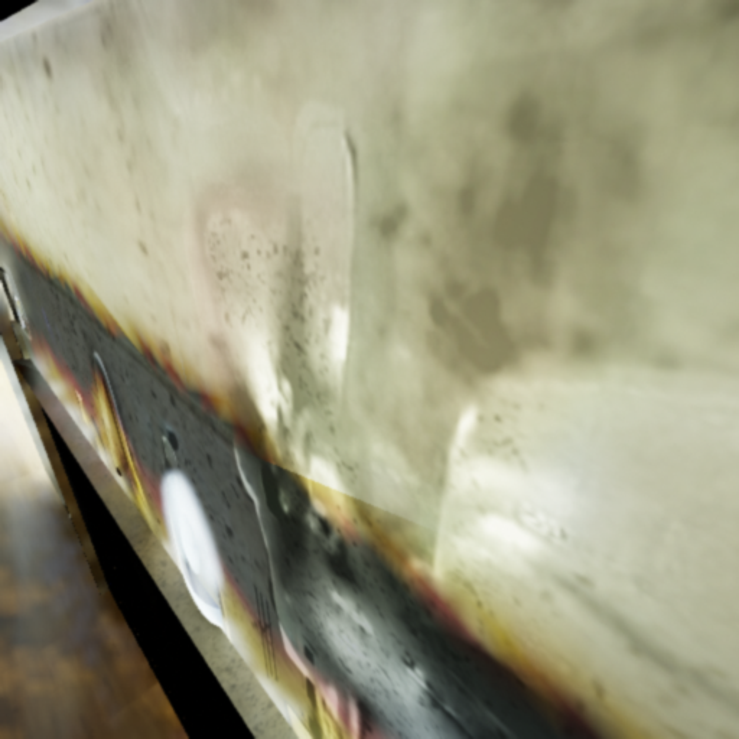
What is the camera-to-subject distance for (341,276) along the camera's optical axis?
7.08 inches

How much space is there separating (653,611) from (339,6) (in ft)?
0.657

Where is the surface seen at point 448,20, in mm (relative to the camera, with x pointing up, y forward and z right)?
(90, 118, 20)

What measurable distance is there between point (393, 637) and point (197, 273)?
0.233 metres

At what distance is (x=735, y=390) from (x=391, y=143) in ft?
0.369

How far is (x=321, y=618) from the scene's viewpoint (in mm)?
306

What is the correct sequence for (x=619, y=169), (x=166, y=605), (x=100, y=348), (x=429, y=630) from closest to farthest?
(x=619, y=169) → (x=429, y=630) → (x=100, y=348) → (x=166, y=605)

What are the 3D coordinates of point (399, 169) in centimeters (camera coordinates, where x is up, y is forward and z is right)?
(6.3, 14.3, 0.9)

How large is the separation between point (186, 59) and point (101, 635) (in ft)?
5.517

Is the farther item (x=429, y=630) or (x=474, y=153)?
(x=429, y=630)

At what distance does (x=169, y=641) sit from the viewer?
83.2 centimetres

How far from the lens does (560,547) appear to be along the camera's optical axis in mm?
145

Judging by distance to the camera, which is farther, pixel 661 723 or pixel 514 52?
pixel 661 723

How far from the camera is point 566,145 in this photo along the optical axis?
10.7 centimetres

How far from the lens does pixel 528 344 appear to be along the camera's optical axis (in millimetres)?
130

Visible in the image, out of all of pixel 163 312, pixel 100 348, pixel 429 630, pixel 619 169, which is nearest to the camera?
pixel 619 169

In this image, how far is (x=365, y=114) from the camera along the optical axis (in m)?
0.146

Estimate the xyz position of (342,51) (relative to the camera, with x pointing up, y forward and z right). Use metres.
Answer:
(0.101, 0.145, -0.008)

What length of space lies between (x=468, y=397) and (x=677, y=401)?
60mm

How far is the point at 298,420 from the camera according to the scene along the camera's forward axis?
242 millimetres

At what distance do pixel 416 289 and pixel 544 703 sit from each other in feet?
0.535

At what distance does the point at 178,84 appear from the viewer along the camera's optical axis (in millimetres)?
222

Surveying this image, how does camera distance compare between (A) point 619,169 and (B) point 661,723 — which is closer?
(A) point 619,169
